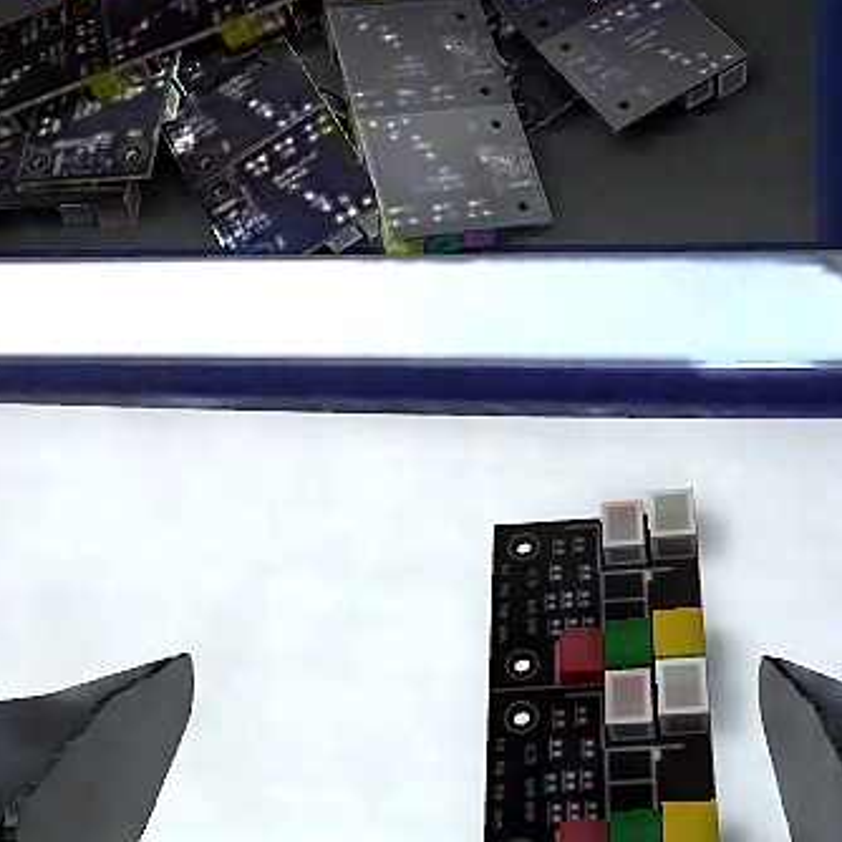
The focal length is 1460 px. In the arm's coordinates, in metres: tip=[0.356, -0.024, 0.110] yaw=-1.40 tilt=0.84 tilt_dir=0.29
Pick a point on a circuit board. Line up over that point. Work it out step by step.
Circuit board: pixel (679, 54)
Where the gripper would land: below the image
Offset right in the image: about 0.033 m
Offset up in the image: about 0.202 m
Image right, in the arm's axes = (cos(yaw), sin(yaw)) = (cos(-1.40), sin(-1.40)) = (0.170, -0.985)
Image up, in the arm's axes = (-sin(yaw), cos(yaw)) = (0.985, 0.170)
Move = offset right * image right + offset up * image up = 0.033 * (0.170, -0.985) + 0.202 * (0.985, 0.170) = (0.205, 0.002) m
Target = tip + move = (0.356, -0.024) + (0.205, 0.002) = (0.561, -0.022) m
Distance to move = sqrt(0.205^2 + 0.002^2) = 0.205 m
Lined up before moving (within 0.02 m)? 0.205 >= 0.02, so no
